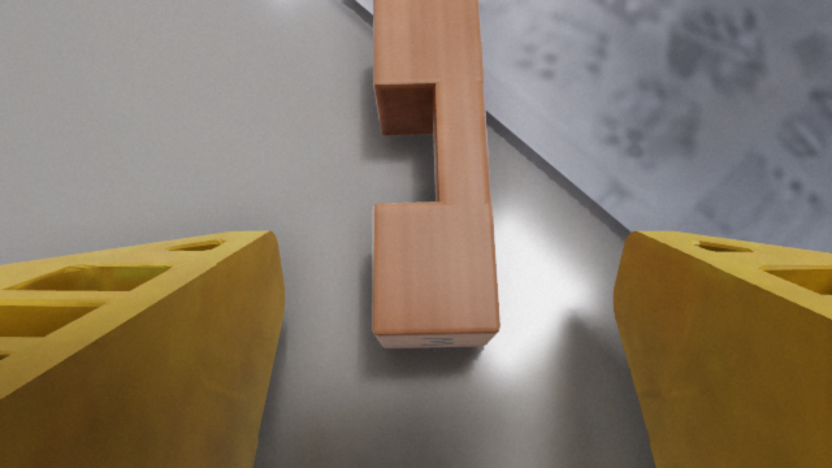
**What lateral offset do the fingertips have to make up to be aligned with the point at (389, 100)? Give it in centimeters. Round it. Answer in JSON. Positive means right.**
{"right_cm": -1}

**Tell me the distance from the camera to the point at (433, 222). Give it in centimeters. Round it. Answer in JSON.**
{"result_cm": 8}

